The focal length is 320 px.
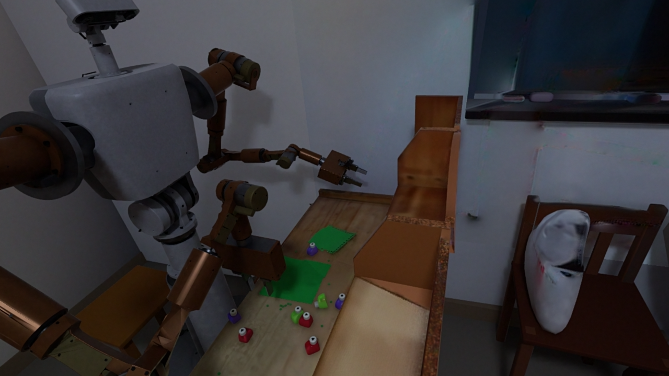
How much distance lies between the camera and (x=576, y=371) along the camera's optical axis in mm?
1374

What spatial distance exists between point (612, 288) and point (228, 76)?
149.6 cm

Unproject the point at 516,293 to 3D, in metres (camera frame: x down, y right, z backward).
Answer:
(0.380, 0.653, -1.164)

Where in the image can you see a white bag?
(552,251)

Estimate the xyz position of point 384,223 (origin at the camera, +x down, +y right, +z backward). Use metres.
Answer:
(0.049, 0.069, -0.446)

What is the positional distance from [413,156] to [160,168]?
24.14 inches

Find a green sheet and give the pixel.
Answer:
[331, 241]

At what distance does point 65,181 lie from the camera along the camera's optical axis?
0.61 metres

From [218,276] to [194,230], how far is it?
191 millimetres

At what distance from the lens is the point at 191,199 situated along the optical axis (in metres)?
0.94

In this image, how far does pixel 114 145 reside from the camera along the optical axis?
0.68 m

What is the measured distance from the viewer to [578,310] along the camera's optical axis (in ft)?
3.52

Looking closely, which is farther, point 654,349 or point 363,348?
point 654,349

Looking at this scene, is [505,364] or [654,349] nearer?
[654,349]

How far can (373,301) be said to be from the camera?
1.538 ft

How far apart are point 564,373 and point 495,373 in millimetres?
282

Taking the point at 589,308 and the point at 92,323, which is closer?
the point at 589,308

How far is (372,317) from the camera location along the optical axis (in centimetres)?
44.6

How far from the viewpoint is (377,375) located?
1.233ft
